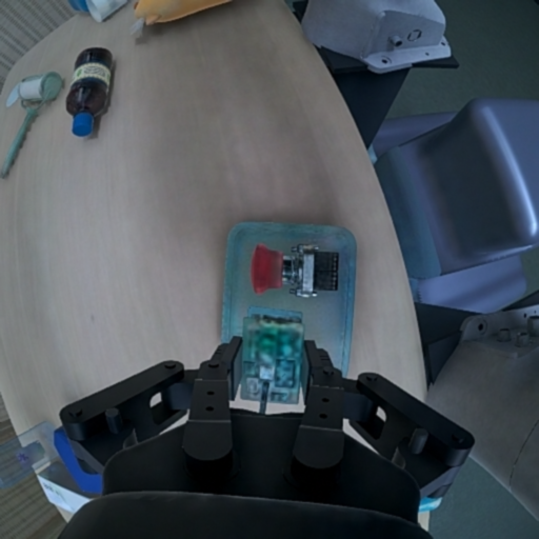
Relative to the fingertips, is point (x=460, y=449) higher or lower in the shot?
Lower

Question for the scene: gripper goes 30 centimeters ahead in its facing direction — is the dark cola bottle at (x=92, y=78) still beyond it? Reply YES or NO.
NO

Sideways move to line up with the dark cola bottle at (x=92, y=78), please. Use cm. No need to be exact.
Left by 25 centimeters

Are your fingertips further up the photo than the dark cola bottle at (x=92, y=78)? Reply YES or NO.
NO

